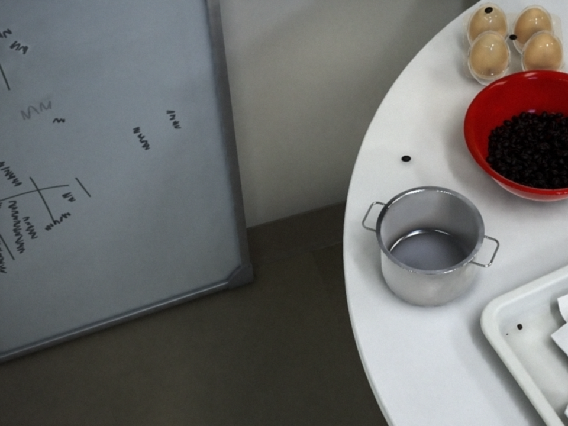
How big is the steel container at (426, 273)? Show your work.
Real size ≈ 11.2 cm
Opposite edges: (411, 188), (457, 298)
Apparent size = √((457 − 411)² + (298 − 188)²) = 119 px
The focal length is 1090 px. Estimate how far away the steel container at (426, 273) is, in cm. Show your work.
Depth = focal length × real size / apparent size = 1090 × 11.2 / 119 = 102.6 cm
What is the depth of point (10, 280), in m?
1.71
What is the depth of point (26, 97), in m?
1.46
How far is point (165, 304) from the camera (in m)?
1.89
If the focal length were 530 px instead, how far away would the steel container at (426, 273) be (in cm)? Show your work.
Depth = focal length × real size / apparent size = 530 × 11.2 / 119 = 49.9 cm
